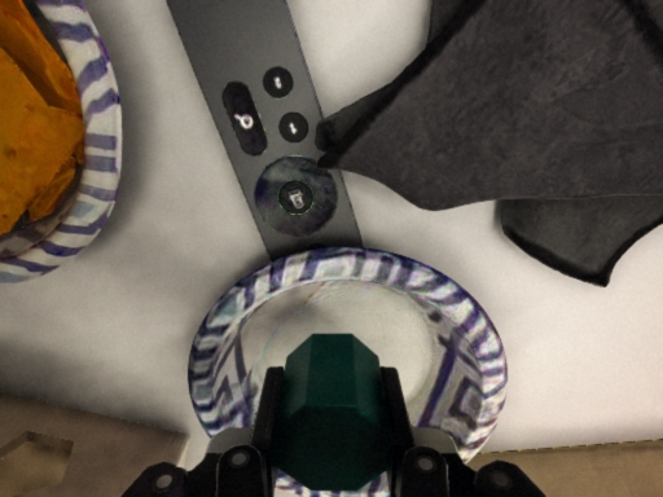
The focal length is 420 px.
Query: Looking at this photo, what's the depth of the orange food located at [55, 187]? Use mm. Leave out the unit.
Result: 175
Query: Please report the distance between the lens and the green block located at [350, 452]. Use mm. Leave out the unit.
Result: 133
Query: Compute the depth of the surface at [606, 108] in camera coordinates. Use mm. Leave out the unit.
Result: 144
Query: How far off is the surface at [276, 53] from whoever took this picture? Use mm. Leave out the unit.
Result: 169
